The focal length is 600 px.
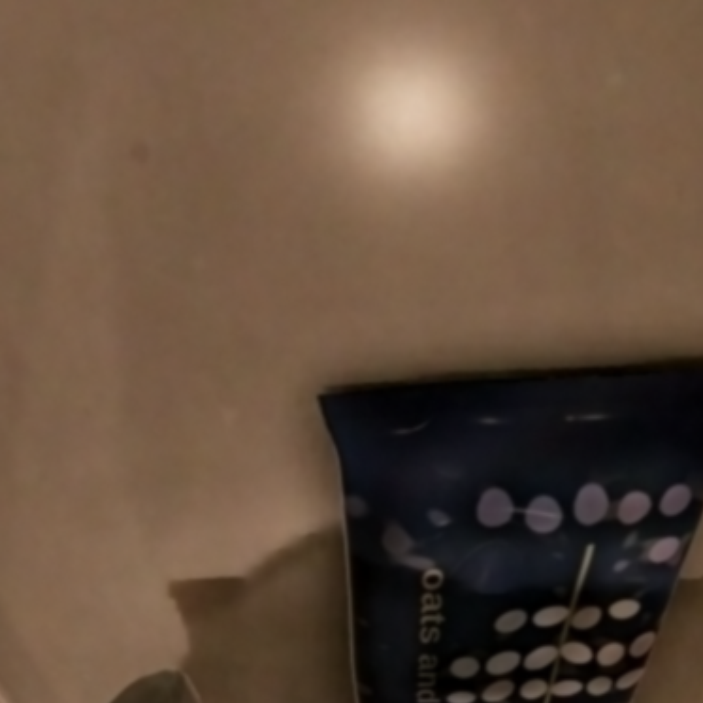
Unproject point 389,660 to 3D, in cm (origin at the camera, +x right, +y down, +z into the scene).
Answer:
(0.6, 5.4, 9.4)

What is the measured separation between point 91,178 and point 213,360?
0.035 m

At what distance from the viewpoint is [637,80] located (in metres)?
0.074

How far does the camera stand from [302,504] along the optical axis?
0.100 m

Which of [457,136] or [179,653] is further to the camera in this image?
[179,653]

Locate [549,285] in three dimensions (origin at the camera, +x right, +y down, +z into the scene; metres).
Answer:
(0.029, -0.010, 0.085)

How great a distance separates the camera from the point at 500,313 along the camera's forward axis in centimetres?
8.7

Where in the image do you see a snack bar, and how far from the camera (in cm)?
(498, 666), 9.2 cm

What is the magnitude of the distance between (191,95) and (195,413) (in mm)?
50

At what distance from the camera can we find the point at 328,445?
0.316ft

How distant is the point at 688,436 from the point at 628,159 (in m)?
0.043

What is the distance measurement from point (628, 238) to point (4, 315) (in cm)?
10.4

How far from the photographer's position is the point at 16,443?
0.335ft

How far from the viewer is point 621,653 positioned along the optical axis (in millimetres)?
90

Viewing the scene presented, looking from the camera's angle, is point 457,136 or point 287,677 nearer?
point 457,136

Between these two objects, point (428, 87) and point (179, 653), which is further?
point (179, 653)

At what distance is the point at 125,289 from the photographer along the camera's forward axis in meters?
0.091

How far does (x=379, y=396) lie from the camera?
87mm
